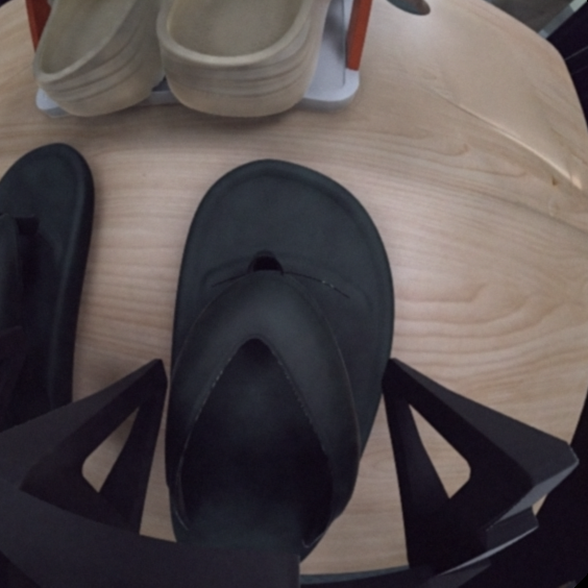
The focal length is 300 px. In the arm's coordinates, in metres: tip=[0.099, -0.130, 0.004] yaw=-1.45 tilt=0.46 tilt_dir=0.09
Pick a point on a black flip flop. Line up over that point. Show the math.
Black flip flop: at (310, 252)
Going straight down, the gripper lands at: (272, 355)
Error right in the image ≈ 0.018 m
Error up in the image ≈ 0.051 m
Image right, in the arm's axes = (cos(yaw), sin(yaw)) = (cos(-1.45), sin(-1.45)) = (0.121, -0.993)
Image up, in the arm's axes = (-sin(yaw), cos(yaw)) = (0.993, 0.121)
Move = error right * image right + error up * image up = 0.018 * (0.121, -0.993) + 0.051 * (0.993, 0.121) = (0.053, -0.012) m
Target = tip + move = (0.099, -0.130) + (0.053, -0.012) = (0.152, -0.142) m
Distance to move = sqrt(0.053^2 + (-0.012)^2) = 0.054 m
Already lined up (within 0.02 m)? 0.054 >= 0.02, so no
